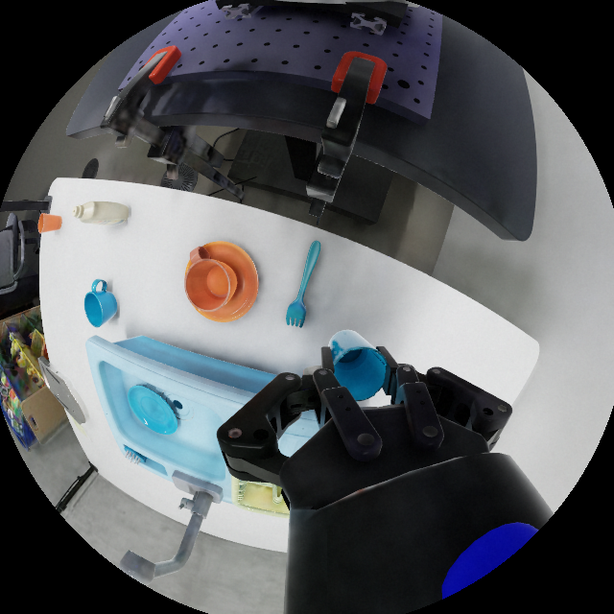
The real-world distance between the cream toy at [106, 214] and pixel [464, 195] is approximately 400 millimetres.
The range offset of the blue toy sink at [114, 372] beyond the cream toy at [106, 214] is 35 millimetres.
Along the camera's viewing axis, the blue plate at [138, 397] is 266 millimetres out.
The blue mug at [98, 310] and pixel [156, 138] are 296 millimetres apart.
